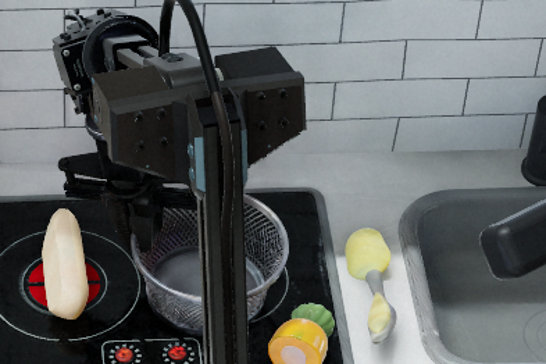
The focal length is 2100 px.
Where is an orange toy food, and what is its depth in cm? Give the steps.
Position in the image: (292, 345)
Opposite edges: (279, 327), (326, 350)
Apparent size = √((326 - 279)² + (350 - 327)²) = 52 px
Actual size ≈ 3.6 cm
Depth = focal length × actual size / apparent size = 2100 × 3.6 / 52 = 145.4 cm
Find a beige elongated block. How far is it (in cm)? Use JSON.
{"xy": [68, 270], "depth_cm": 144.7}
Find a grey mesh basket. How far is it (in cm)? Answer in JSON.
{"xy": [166, 289], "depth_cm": 141.3}
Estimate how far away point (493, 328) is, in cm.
156.6
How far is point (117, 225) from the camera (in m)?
1.44
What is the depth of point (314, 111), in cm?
156.2
